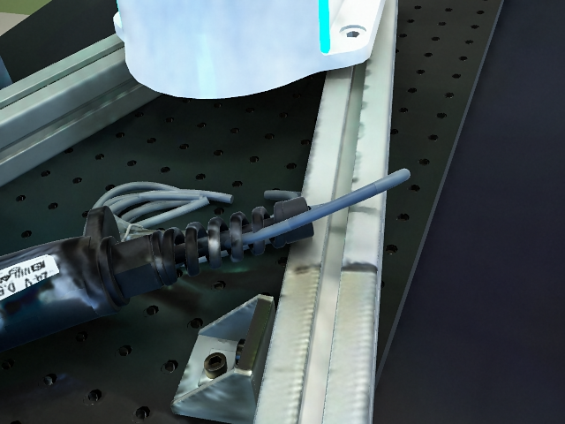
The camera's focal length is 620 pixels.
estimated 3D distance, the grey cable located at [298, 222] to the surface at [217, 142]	16.6 cm.
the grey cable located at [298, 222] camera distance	25.7 cm.
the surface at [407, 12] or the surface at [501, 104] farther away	The surface at [407, 12].
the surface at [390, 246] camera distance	32.5 cm.
